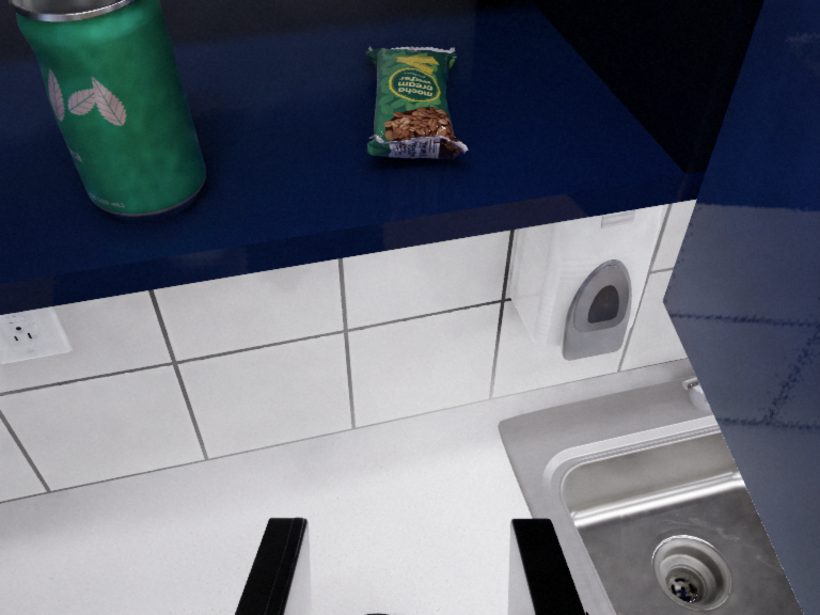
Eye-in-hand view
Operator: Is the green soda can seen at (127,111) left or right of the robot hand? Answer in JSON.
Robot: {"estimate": "left"}
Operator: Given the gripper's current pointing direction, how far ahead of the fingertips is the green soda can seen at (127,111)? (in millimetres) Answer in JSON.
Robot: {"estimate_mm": 199}
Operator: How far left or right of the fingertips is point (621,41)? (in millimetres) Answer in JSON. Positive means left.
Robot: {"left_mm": -120}
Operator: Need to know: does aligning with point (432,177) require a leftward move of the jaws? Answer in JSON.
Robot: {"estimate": false}
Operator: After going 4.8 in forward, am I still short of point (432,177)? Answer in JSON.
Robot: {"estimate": true}
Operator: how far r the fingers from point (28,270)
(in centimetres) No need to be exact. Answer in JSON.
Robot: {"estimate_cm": 27}
